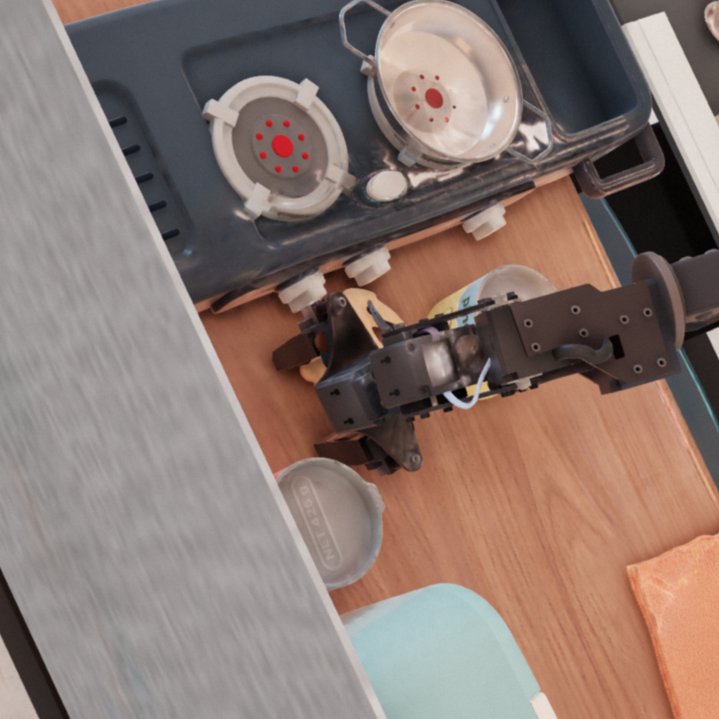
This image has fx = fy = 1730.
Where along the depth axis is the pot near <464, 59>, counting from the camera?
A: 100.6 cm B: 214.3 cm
A
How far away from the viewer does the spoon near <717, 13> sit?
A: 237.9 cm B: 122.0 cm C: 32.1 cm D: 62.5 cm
B
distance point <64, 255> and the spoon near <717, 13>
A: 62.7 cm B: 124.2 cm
A
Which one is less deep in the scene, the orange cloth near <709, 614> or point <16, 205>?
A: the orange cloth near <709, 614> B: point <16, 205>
B
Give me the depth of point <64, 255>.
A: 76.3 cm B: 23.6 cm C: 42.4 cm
A
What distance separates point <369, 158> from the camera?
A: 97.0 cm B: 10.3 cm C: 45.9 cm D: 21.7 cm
A
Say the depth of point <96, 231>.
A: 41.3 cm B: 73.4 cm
B
